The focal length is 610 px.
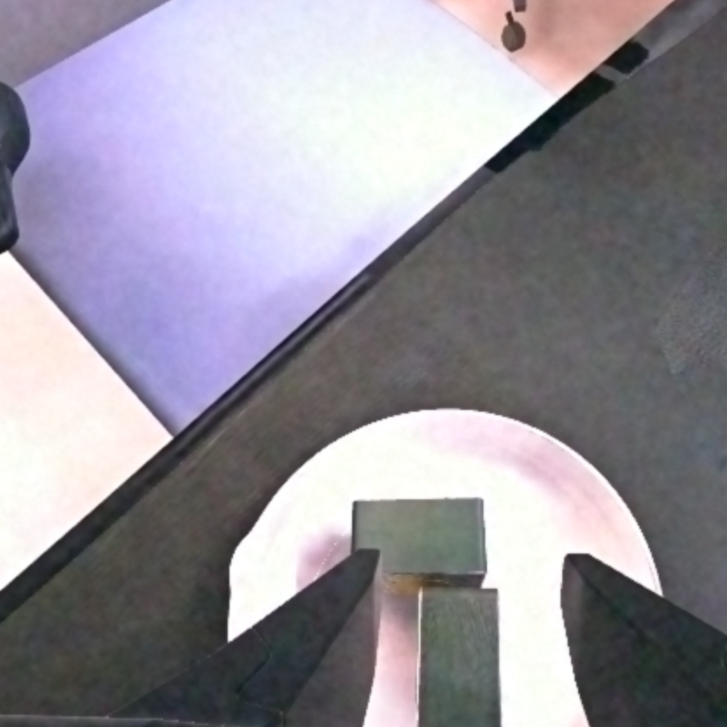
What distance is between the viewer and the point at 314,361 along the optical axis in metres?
0.233

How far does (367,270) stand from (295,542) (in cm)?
11.6

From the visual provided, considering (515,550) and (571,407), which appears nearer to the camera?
(515,550)

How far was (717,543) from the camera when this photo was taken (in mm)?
185

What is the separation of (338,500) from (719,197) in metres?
0.209

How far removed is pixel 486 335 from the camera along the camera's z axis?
23.3 cm

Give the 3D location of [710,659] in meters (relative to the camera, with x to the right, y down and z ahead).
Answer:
(0.038, 0.033, 0.061)

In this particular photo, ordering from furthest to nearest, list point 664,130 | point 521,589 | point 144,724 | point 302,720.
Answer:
1. point 664,130
2. point 521,589
3. point 302,720
4. point 144,724

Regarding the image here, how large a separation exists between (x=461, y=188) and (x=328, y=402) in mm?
117

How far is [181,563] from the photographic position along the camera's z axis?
19.9cm

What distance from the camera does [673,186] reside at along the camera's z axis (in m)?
0.263

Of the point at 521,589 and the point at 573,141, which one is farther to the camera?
the point at 573,141

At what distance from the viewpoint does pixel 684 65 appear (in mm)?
300

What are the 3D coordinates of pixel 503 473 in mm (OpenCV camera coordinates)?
(46, 37, 195)

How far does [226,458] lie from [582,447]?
125 mm

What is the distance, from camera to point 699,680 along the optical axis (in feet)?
0.185

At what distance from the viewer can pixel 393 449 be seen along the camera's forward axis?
0.642 feet

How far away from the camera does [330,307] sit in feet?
0.810

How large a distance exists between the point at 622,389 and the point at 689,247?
0.076m

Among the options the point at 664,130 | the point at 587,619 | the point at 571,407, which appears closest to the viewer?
the point at 587,619

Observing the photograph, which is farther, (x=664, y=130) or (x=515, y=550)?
(x=664, y=130)

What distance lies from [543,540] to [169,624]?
121mm

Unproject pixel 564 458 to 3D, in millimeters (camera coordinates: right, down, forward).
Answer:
(61, 28, 177)
